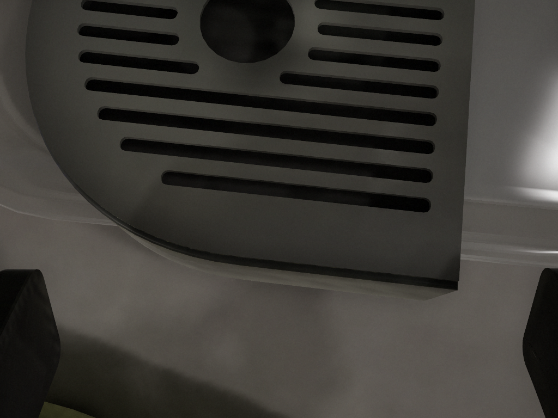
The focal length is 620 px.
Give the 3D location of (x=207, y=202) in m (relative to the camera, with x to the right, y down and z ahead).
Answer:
(-0.015, -0.001, 0.127)

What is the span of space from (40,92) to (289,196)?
2.34 inches

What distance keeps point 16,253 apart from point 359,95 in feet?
0.40

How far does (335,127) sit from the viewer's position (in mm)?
131

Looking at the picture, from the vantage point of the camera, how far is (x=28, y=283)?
0.329 ft

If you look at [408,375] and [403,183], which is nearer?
[403,183]

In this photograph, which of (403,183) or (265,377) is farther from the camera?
(265,377)

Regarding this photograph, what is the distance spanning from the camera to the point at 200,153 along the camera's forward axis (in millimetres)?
149

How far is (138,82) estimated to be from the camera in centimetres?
13.3

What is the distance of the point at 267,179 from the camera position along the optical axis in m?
0.13

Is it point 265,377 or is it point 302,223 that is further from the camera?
point 265,377

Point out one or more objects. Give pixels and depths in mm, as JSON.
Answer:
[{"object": "drip grille", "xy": [81, 137], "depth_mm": 130}]

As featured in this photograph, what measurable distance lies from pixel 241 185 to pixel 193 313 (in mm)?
62

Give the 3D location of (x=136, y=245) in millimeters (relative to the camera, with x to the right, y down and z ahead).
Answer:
(-44, 11, 192)

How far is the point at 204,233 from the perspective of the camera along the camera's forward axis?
4.93 inches

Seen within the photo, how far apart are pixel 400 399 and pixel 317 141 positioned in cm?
9.3

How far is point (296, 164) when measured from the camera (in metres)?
0.15

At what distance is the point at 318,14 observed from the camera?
0.14 meters
